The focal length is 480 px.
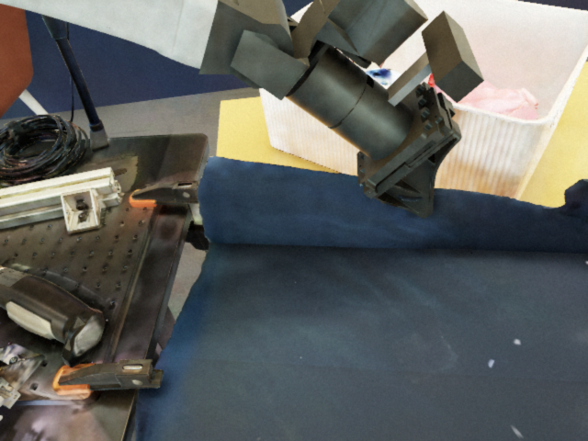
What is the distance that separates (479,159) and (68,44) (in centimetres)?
60.5

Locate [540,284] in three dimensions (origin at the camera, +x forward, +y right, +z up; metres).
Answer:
(0.512, 0.265, -0.068)

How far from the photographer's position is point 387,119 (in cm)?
40.8

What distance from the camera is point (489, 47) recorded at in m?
0.725

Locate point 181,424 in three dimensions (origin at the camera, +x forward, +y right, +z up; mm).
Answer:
(449, -106, -191)

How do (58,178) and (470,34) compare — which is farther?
(470,34)

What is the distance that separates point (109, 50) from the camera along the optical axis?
2098 millimetres

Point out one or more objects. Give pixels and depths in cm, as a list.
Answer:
- black cable coil (24, 130): 79.1 cm

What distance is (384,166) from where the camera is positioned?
0.425 m

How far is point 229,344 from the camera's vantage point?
501 millimetres

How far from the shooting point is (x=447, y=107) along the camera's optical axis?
0.424 metres

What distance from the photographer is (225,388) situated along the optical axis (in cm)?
47.0

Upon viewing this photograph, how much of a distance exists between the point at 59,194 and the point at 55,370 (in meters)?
0.244

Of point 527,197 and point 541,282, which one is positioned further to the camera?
point 527,197

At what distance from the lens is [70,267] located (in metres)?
0.590

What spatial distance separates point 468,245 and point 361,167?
0.586 feet

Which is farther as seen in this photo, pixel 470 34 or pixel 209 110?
pixel 209 110

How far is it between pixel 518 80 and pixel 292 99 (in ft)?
1.597
